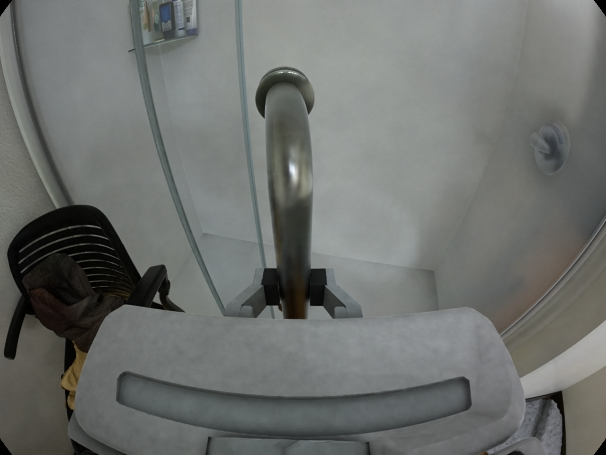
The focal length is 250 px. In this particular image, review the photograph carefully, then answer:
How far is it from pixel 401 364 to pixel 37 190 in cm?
97.7

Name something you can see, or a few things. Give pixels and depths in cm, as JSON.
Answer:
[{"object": "dark cloth", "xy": [59, 295], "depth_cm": 43.7}, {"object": "black chair", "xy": [66, 218], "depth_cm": 45.3}]

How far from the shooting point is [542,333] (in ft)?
1.446

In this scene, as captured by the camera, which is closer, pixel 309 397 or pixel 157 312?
pixel 309 397

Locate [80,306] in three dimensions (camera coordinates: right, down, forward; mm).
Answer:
(-588, 208, 467)

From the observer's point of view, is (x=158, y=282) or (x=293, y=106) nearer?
(x=293, y=106)

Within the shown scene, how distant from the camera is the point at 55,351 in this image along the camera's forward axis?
21.26 inches

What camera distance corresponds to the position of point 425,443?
51mm

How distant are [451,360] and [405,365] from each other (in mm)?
22

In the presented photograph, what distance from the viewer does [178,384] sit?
7.7 centimetres

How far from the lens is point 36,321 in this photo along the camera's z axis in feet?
1.561

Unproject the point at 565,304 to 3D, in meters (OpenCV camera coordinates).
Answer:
(0.674, 0.197, 0.378)

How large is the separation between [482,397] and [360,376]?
52 mm

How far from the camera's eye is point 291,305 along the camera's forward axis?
14.6cm

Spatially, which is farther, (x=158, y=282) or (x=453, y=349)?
(x=158, y=282)

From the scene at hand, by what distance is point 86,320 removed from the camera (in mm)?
478

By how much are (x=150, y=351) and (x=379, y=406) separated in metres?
0.095

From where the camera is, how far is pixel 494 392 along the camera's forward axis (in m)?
0.064
